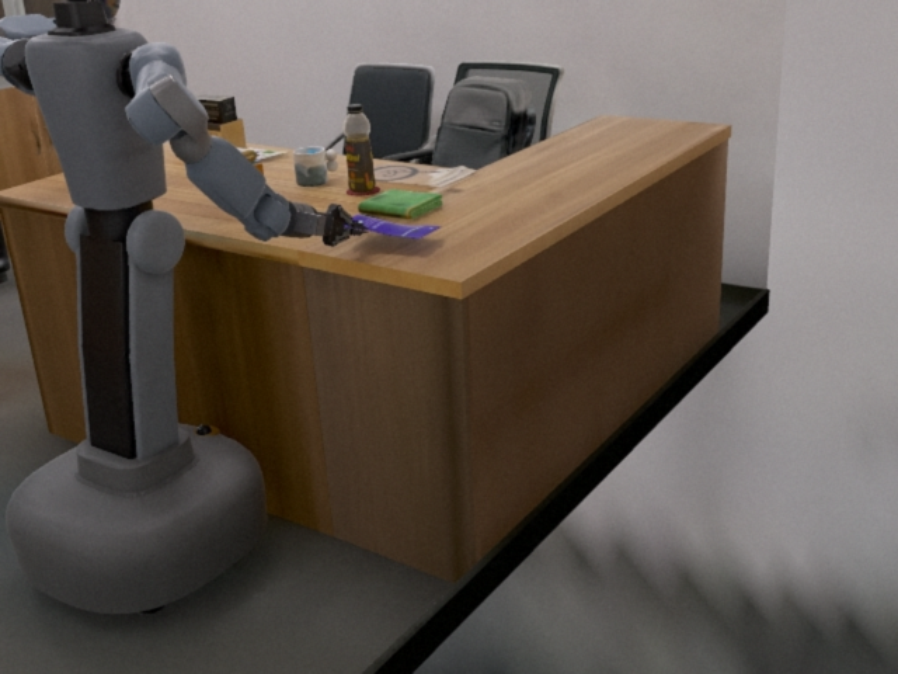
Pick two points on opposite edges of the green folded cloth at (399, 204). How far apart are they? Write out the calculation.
Physical size ≈ 19.2 cm
Endpoints: (362, 201), (437, 207)
Size in the image = √((437 - 362)² + (207 - 201)²) = 75 px
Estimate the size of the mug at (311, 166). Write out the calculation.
Physical size ≈ 12.5 cm
Endpoints: (294, 166), (338, 166)
Size in the image = 338 - 294 = 44 px
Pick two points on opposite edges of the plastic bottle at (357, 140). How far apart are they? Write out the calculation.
Physical size ≈ 21.3 cm
Endpoints: (355, 111), (362, 192)
Size in the image = √((362 - 355)² + (192 - 111)²) = 81 px
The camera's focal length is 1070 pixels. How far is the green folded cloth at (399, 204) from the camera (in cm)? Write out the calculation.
Depth = focal length × physical size / size in the image = 1070 × 19.2 / 75 = 273.9 cm
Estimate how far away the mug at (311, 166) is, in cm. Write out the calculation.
Depth = focal length × physical size / size in the image = 1070 × 12.5 / 44 = 304.0 cm
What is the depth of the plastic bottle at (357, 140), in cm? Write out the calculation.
Depth = focal length × physical size / size in the image = 1070 × 21.3 / 81 = 281.4 cm
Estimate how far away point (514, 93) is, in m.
3.630
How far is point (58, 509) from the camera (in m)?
2.490
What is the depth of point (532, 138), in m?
3.681
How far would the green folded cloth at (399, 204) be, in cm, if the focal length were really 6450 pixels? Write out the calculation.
Depth = focal length × physical size / size in the image = 6450 × 19.2 / 75 = 1651.2 cm
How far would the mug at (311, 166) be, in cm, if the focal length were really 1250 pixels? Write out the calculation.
Depth = focal length × physical size / size in the image = 1250 × 12.5 / 44 = 355.1 cm
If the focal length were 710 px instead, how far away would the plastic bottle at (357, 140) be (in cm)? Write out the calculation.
Depth = focal length × physical size / size in the image = 710 × 21.3 / 81 = 186.7 cm
